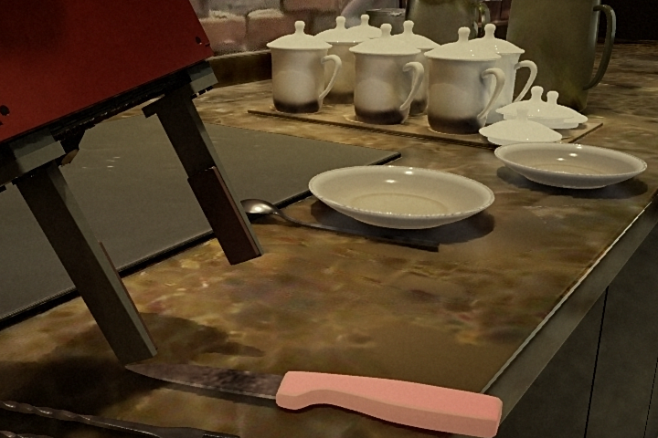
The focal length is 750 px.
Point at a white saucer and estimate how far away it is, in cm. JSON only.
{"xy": [391, 189], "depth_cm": 71.6}
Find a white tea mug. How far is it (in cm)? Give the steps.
Position in the image: (471, 89)
Endpoints: (464, 134), (466, 60)
Apparent size = √((466 - 464)² + (134 - 60)²) = 74 px
Actual size ≈ 9.8 cm
Distance from the camera = focal length × actual size / apparent size = 750 × 9.8 / 74 = 99.3 cm
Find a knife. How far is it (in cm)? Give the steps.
Position in the image: (360, 391)
Endpoints: (138, 364), (500, 417)
Apparent size = √((500 - 138)² + (417 - 364)²) = 366 px
Actual size ≈ 18.1 cm
Distance from the camera = focal length × actual size / apparent size = 750 × 18.1 / 366 = 37.1 cm
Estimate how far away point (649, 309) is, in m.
1.122
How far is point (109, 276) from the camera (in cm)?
31.7
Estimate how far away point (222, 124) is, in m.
1.060
